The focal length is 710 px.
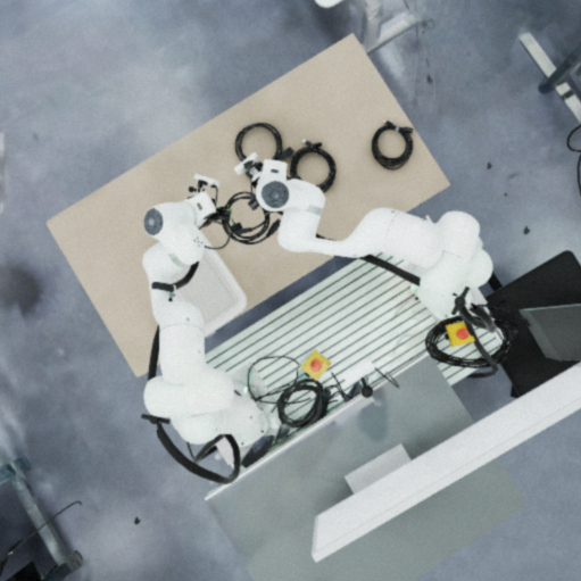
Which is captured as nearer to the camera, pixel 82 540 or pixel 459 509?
pixel 459 509

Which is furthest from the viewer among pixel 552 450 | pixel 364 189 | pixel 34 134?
pixel 34 134

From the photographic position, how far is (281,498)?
2.373 metres

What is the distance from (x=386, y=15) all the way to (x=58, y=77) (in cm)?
154.7

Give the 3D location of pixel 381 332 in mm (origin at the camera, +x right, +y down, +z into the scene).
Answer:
(313, 144, 2423)

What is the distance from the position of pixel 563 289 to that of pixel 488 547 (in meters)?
1.220

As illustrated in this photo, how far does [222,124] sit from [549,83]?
5.271ft

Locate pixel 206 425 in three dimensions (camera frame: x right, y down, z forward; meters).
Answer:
(-0.212, 0.342, 1.801)

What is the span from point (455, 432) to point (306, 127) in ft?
3.697

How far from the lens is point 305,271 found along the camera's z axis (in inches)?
91.02

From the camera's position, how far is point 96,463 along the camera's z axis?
10.590 feet

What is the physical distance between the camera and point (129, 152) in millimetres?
3265

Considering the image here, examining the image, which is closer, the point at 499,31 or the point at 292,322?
the point at 292,322

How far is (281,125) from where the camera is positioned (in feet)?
7.671

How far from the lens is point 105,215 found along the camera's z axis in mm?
2360

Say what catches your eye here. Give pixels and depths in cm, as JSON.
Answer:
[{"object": "black power cable", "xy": [240, 231], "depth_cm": 213.9}, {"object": "black coiled usb cable", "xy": [399, 129], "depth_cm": 229.8}]

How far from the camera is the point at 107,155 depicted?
3272 mm

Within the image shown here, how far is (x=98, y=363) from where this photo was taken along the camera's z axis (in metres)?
3.242
